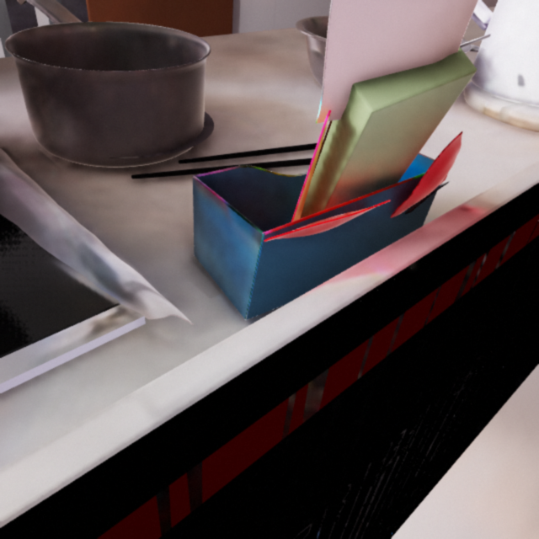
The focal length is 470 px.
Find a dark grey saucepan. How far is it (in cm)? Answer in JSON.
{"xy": [103, 101], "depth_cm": 34.5}
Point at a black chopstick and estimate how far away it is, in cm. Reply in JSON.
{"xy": [296, 162], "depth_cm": 41.2}
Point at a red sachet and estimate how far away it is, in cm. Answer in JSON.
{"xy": [428, 186], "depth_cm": 26.6}
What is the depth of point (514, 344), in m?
0.742
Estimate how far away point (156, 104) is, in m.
0.361
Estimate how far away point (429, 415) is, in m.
0.530
